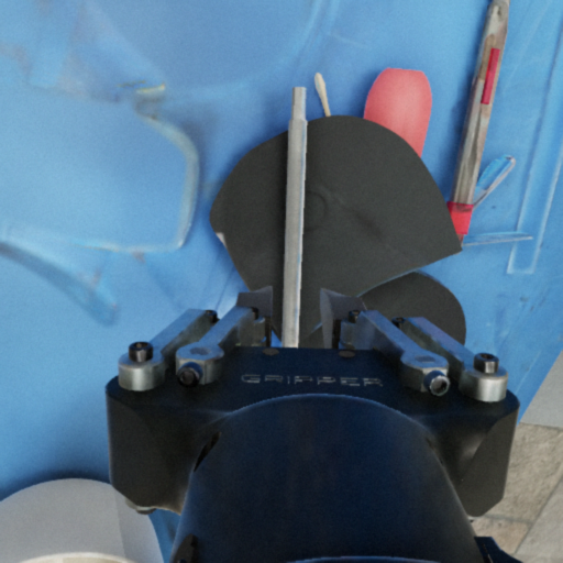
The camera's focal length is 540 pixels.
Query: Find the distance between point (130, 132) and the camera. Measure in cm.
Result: 23.8 cm.
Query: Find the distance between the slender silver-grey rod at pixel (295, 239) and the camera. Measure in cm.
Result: 25.1 cm.
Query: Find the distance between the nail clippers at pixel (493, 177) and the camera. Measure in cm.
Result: 29.3 cm.
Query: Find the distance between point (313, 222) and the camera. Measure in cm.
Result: 25.6 cm.
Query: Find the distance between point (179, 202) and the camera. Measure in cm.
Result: 25.6 cm.
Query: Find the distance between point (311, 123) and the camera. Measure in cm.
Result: 24.4 cm.
